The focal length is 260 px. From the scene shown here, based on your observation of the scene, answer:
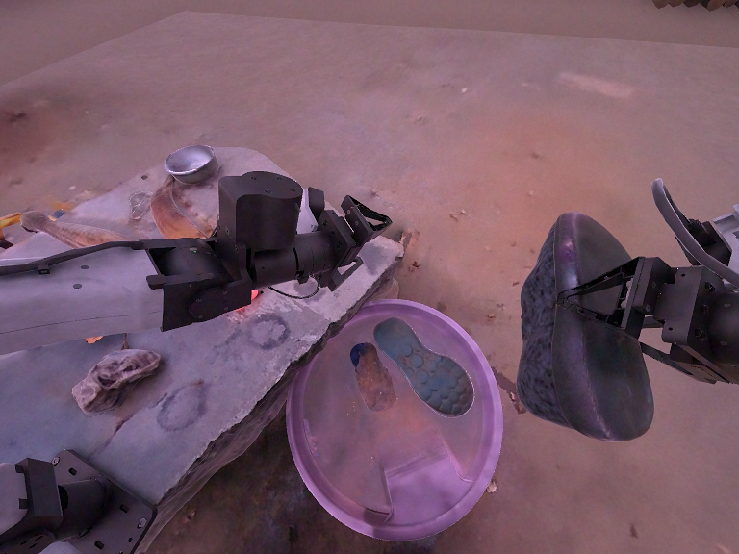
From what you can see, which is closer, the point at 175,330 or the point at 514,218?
the point at 175,330

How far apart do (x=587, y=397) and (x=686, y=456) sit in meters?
0.771

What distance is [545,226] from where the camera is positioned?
101.9 cm

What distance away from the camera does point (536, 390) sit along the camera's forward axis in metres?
0.276

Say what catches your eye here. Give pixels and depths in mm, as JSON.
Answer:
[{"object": "dark shoe", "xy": [578, 385], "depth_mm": 234}, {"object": "small metal bowl", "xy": [186, 165], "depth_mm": 814}]

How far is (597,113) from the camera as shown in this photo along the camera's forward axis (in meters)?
1.434

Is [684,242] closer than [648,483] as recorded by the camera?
Yes

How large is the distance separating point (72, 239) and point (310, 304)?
1.829ft

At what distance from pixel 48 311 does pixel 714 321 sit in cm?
46.8

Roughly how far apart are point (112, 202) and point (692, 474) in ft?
5.431

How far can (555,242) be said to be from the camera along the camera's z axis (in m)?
0.315

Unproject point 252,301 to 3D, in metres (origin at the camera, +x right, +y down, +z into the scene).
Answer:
(-0.251, 0.053, 0.551)

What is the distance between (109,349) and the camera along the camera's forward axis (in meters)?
0.505

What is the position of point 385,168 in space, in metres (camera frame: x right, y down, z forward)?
(0.078, -0.533, 1.264)

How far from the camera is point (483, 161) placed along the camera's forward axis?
125.3cm

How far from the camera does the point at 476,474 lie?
504 mm

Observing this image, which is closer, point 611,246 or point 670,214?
point 670,214

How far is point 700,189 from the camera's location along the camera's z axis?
1.083 m
